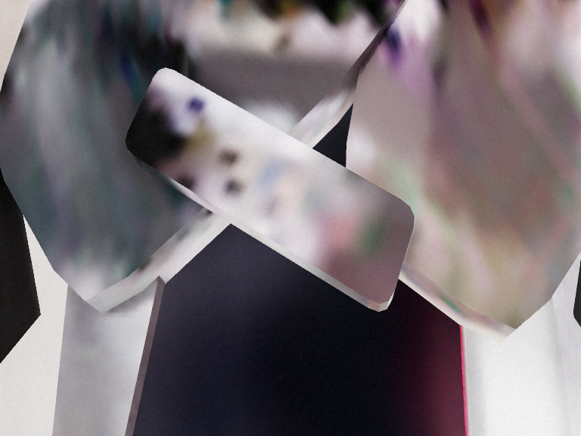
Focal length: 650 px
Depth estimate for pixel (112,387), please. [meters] 0.077 m.
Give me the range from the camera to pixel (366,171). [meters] 0.081 m.
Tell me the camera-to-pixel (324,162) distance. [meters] 0.066 m.
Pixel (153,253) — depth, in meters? 0.077 m.
